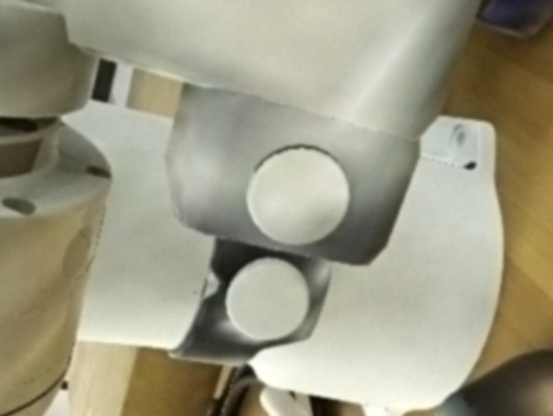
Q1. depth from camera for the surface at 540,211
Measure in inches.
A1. Roughly 15.5 inches

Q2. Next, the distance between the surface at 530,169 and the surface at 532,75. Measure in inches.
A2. Roughly 2.0 inches

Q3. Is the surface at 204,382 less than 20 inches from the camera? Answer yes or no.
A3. No

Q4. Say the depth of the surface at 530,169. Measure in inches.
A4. Roughly 16.1 inches

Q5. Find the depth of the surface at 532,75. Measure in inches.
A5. Roughly 16.7 inches

